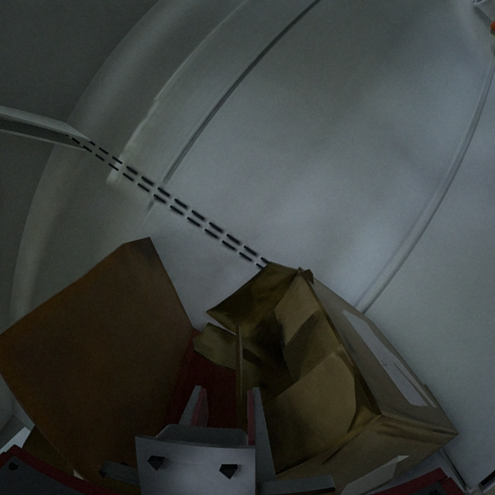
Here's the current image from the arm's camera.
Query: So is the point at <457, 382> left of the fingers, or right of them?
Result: Right
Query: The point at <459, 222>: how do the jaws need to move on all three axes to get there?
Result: 27.6 cm right, 12.0 cm up, 10.5 cm forward
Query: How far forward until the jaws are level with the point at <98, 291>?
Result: Approximately 1.9 cm
